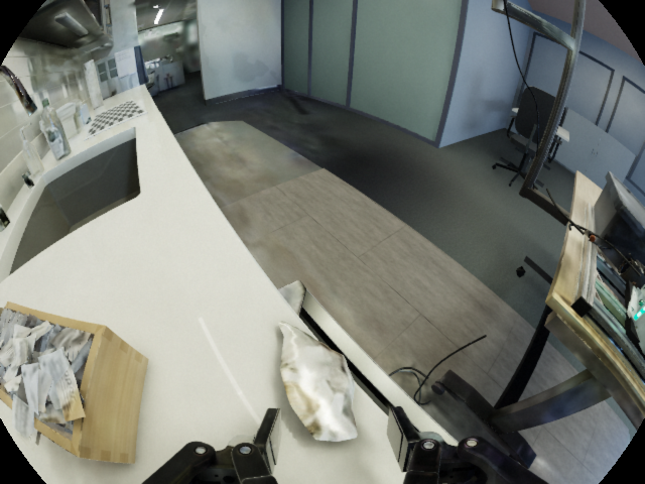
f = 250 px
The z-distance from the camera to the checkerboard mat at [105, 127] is 65 centimetres.
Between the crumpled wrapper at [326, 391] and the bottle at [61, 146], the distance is 101 centimetres.
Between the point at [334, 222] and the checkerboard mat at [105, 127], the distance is 136 centimetres.
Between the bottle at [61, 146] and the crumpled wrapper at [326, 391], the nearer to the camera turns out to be the crumpled wrapper.
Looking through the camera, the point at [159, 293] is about 20 centimetres away.
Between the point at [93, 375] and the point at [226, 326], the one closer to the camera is the point at [93, 375].
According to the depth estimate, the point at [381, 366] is 96 centimetres from the camera.
